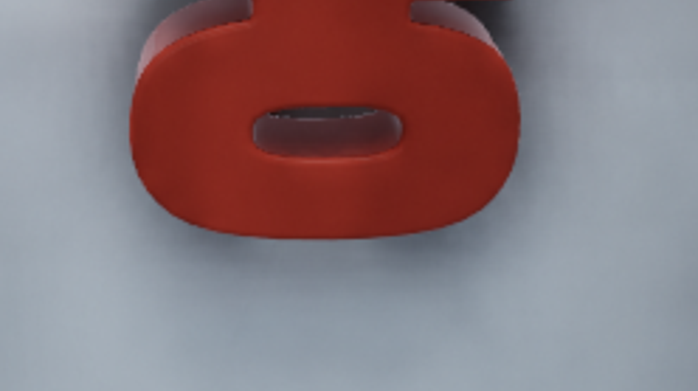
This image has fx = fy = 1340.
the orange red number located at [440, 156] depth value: 13.3 cm
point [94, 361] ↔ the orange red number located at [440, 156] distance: 4.9 cm
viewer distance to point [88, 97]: 14.0 cm
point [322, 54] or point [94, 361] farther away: Point [94, 361]
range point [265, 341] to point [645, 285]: 4.3 cm
